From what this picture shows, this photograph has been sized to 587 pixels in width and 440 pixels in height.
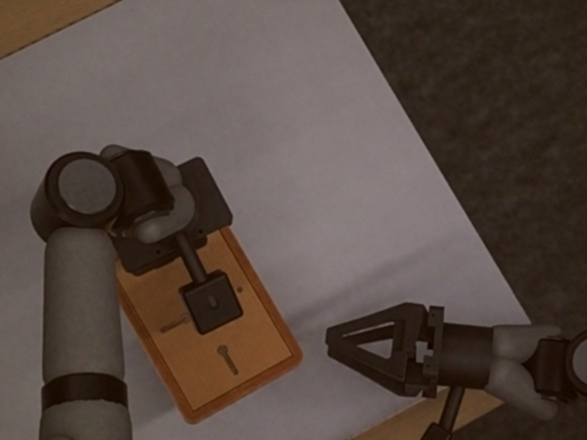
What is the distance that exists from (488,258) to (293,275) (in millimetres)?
193

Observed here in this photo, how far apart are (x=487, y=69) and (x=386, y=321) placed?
975 millimetres

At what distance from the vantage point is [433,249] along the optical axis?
1964 millimetres

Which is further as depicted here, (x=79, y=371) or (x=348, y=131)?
(x=348, y=131)

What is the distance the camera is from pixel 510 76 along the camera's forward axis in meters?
2.67

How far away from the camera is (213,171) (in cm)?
197.3

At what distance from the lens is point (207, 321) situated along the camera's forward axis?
1660mm

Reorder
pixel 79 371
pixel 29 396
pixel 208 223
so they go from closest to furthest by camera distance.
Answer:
pixel 79 371 < pixel 208 223 < pixel 29 396

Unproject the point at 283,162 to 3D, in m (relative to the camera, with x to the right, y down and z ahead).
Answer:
(-0.010, -0.057, 1.980)

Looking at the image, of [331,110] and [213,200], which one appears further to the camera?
[331,110]

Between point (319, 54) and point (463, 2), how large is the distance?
71.9cm

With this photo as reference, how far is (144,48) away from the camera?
6.572ft

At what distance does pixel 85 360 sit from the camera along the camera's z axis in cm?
146.1

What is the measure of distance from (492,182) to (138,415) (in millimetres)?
860

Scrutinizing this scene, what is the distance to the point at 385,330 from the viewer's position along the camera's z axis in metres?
1.81

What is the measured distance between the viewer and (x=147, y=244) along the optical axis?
1681mm

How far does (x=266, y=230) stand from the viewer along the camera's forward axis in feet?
6.43

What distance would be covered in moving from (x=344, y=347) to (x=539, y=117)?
0.98 metres

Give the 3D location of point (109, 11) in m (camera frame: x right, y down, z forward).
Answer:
(-0.185, -0.210, 2.012)

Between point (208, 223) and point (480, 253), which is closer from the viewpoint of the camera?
point (208, 223)

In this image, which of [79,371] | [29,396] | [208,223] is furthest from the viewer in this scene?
[29,396]

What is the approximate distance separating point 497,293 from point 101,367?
599 mm

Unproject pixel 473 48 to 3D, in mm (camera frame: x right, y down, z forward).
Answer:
(241, -230, 2673)
